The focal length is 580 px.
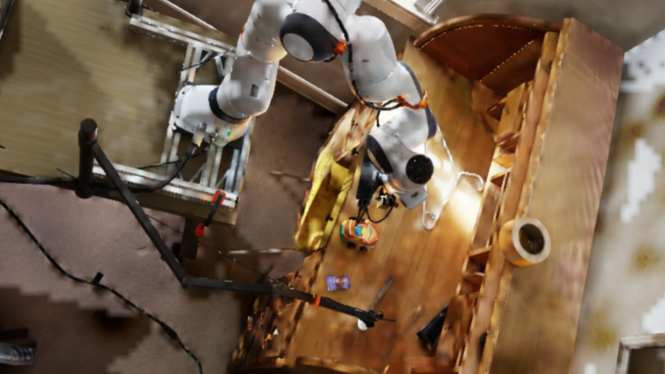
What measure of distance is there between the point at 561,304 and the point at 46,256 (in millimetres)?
1733

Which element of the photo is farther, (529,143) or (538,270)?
(529,143)

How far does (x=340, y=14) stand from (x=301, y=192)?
152.8 cm

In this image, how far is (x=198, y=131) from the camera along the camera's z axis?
1.63 metres

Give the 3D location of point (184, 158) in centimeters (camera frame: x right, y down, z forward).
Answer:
(-41.8, -8.2, 161.3)

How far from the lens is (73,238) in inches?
84.54

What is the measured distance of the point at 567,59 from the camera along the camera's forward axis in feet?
5.92

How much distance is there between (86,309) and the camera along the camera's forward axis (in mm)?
2092

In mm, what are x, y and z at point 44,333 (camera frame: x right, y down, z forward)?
(-1037, 529, 2010)

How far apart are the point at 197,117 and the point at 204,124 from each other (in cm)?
2.8

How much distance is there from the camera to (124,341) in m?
2.11

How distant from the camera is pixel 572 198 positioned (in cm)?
163.9

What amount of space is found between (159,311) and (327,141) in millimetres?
975

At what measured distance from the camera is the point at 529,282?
4.897ft

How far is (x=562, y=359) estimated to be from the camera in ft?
4.80

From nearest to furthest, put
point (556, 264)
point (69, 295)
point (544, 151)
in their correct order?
point (556, 264) < point (544, 151) < point (69, 295)

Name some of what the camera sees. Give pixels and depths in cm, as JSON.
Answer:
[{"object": "orange toy car", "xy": [360, 235], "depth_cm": 177.2}]

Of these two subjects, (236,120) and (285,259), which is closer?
(236,120)
